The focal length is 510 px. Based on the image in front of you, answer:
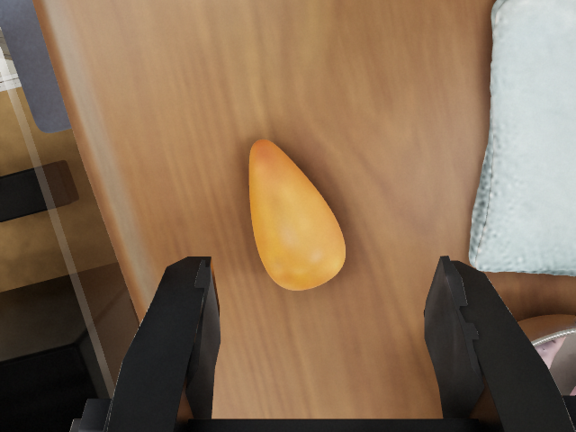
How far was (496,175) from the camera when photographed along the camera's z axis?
0.645 ft

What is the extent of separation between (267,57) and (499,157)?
96 millimetres

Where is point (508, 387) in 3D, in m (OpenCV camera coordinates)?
(0.039, 0.031, 0.091)

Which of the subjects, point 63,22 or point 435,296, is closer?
point 435,296

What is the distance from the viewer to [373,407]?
0.225m

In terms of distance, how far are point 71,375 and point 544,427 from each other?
1.486 feet

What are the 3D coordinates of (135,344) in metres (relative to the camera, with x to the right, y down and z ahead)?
(-0.029, 0.025, 0.098)

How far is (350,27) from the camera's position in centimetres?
19.2

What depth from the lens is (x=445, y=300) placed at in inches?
4.35

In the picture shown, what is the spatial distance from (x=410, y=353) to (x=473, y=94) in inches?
4.34

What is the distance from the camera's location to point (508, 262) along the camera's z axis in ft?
0.668

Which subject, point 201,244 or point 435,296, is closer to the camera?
point 435,296

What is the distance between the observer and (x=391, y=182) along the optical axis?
0.204 meters

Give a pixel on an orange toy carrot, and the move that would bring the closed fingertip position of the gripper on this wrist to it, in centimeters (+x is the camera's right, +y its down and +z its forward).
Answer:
(307, 261), offset (-0.2, -0.2, 5.1)

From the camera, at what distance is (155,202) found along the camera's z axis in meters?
0.205

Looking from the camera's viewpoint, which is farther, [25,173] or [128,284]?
[25,173]

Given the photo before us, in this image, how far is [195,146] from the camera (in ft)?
0.657

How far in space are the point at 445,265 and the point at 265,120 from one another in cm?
10.7
